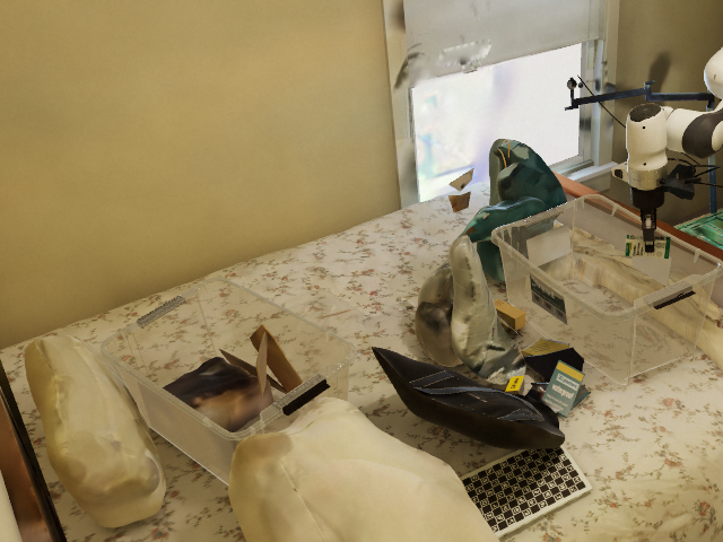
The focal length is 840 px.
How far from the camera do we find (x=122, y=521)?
74.56 inches

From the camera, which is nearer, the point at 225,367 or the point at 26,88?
the point at 225,367

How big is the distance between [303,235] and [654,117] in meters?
1.605

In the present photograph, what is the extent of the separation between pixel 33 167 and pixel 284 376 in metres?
1.074

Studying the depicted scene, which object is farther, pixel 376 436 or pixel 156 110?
pixel 156 110

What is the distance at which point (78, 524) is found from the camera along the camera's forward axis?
195.8cm

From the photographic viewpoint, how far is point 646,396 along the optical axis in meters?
2.132

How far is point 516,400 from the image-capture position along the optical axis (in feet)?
6.888

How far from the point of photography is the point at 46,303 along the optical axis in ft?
9.090

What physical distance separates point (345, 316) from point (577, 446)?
0.841m

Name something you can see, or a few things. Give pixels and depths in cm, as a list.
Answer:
- small white box (632, 242): 202.8 cm
- clear plastic bin (559, 306): 223.3 cm
- pillow (87, 438): 182.4 cm
- brown cardboard (258, 339): 212.9 cm
- grey bag (455, 317): 223.5 cm
- black bag (505, 412): 195.1 cm

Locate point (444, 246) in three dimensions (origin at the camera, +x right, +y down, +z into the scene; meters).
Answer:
(0.287, -0.084, 2.901)

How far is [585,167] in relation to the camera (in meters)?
3.812

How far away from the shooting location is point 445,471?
71.49 inches

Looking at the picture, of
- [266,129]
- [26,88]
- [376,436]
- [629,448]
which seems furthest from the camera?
[266,129]

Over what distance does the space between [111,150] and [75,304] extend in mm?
540

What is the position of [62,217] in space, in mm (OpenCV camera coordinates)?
(-947, -170, 2681)

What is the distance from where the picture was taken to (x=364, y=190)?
3235mm
